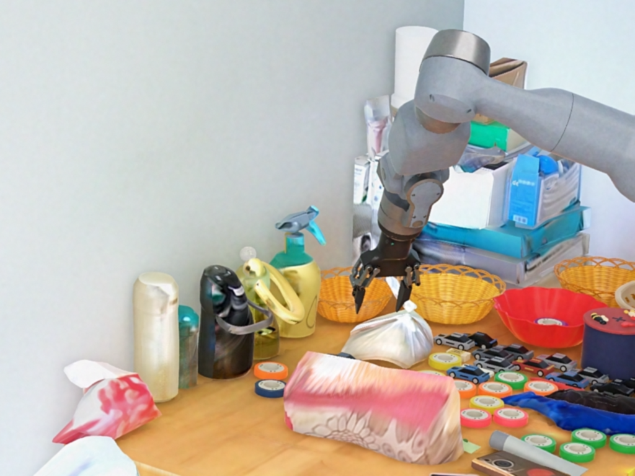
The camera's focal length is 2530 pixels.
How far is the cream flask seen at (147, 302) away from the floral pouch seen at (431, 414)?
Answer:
0.47 m
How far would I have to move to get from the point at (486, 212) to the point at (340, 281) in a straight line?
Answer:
0.28 m
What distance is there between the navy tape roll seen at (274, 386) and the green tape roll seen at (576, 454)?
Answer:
0.50 m
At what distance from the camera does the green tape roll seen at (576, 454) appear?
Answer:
3.74 m
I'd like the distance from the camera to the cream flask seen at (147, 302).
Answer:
3.80 m
